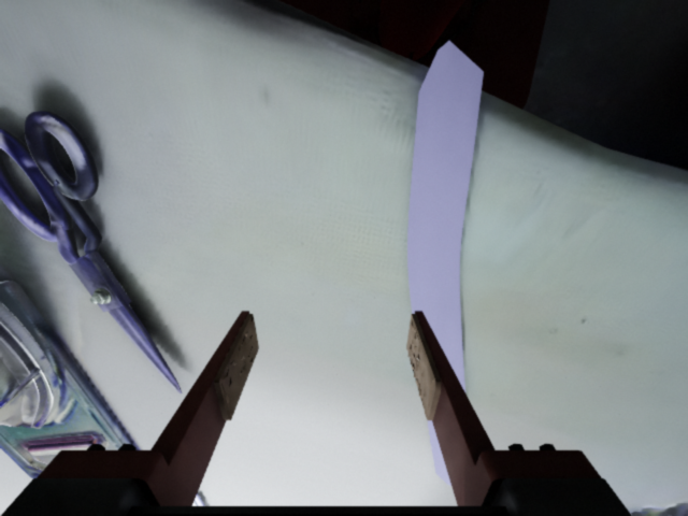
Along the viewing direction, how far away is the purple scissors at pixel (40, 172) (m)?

0.19

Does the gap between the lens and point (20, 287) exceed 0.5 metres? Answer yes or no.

no

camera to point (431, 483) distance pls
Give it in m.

0.30

